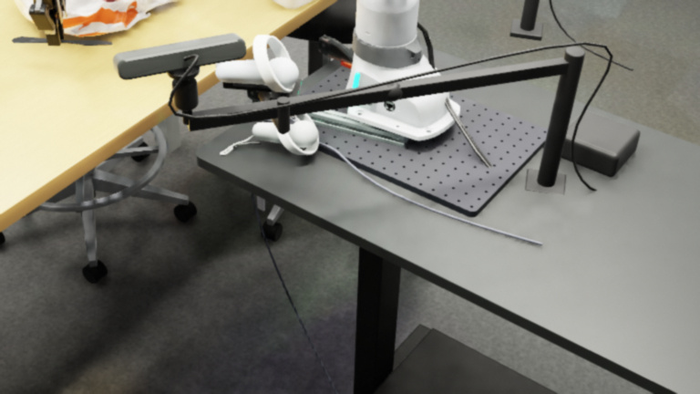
How far away does the chair at (x=118, y=185) sit from the point where this was shot in feet?

9.2

Does the camera see point (x=144, y=18) at a greater distance than point (x=489, y=255)? (yes/no)

yes

What's the distance to the controller at (x=262, y=70) from the camera position in feet?

4.4

the depth at point (x=75, y=270) in feet?

8.8

At what distance from the camera does point (x=645, y=186) appear in feet?

5.4

